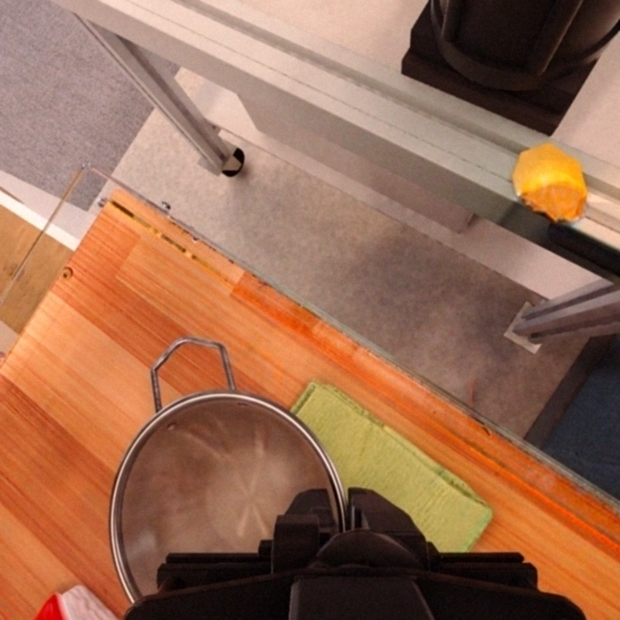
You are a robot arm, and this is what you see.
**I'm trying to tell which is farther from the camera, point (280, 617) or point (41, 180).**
point (41, 180)

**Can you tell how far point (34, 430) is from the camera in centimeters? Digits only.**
24.7

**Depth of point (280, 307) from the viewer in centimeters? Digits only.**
22.6

